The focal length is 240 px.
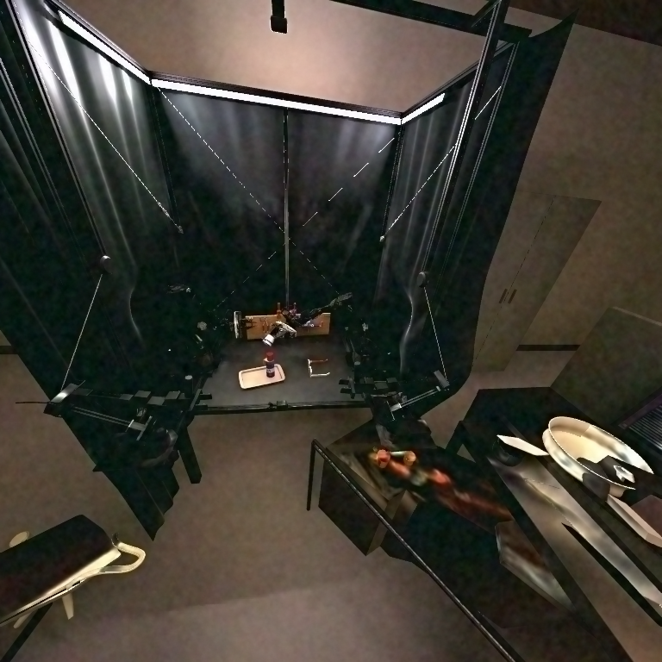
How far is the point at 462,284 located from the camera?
85.3cm

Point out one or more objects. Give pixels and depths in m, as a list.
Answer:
- flat tray (247, 378): 1.278 m
- white bowl (571, 445): 0.838 m

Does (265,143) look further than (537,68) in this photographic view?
Yes

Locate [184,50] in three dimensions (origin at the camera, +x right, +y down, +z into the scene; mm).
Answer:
(-935, -1795, 1525)

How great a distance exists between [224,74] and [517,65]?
6.121ft

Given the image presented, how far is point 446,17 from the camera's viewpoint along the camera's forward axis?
556 millimetres

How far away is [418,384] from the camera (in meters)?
0.916

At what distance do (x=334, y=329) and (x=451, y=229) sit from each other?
1095 millimetres

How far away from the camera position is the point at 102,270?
625 mm

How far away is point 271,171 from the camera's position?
129.3cm

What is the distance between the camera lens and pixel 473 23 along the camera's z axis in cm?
56.1

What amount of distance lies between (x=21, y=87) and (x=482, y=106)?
48.51 inches

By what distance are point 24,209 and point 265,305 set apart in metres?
1.118

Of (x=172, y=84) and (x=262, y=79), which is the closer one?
(x=172, y=84)

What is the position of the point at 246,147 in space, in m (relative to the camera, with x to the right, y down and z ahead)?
(-0.436, -0.950, 1.236)

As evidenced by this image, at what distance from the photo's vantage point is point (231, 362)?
1.387m

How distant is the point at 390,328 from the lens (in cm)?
149.9

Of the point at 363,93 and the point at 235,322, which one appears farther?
the point at 363,93
